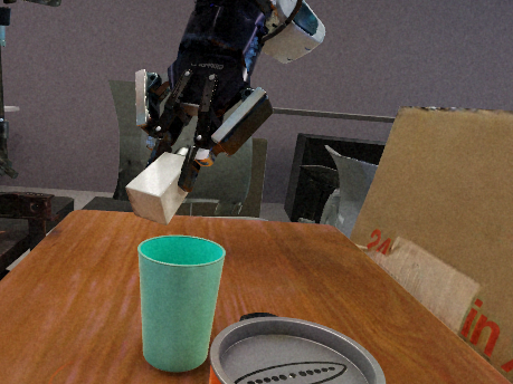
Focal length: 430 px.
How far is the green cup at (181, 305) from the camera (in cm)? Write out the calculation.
True size ≈ 7.8 cm
Edge pixels: (181, 235), (181, 371)
Apparent size = 371 − 235 = 136 px
Distance = focal length × true size ÷ apparent size = 430 × 7.8 ÷ 136 = 24.7 cm
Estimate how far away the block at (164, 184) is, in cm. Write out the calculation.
True size ≈ 4.3 cm
Edge pixels: (148, 166), (181, 203)
Apparent size = √((181 − 148)² + (203 − 166)²) = 50 px
Distance = focal length × true size ÷ apparent size = 430 × 4.3 ÷ 50 = 37.0 cm
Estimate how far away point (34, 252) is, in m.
0.40
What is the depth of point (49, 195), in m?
0.45
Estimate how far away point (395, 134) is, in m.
0.52
